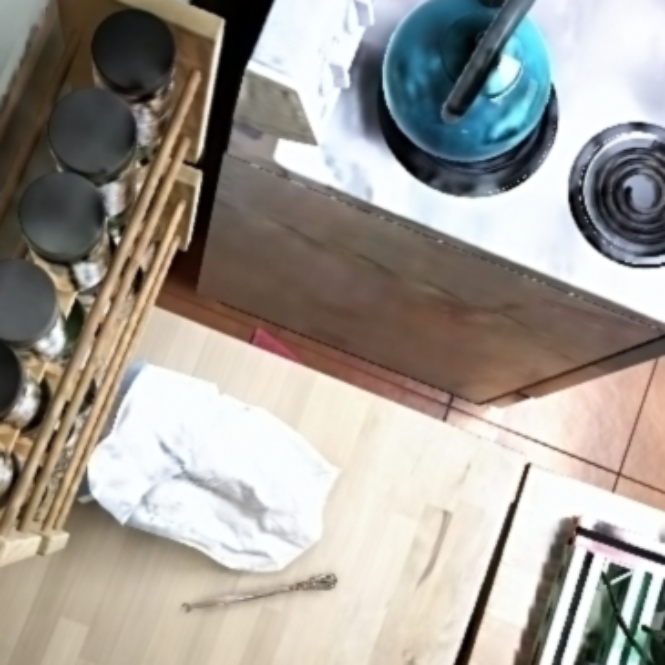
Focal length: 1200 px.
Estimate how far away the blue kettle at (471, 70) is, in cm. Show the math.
True size ≈ 18.7 cm
Opposite edges: (402, 131), (530, 19)
Size in the image = √((530 − 402)² + (131 − 19)²) = 170 px
Depth = focal length × true size ÷ size in the image = 1200 × 18.7 ÷ 170 = 132.0 cm
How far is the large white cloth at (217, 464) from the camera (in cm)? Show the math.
True size ≈ 16.2 cm
Opposite edges: (186, 544), (243, 402)
Size in the image = √((243 − 186)² + (544 − 402)²) = 153 px
Depth = focal length × true size ÷ size in the image = 1200 × 16.2 ÷ 153 = 127.1 cm
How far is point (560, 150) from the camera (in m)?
1.445
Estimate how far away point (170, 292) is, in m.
2.299
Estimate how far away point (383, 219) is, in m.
1.449
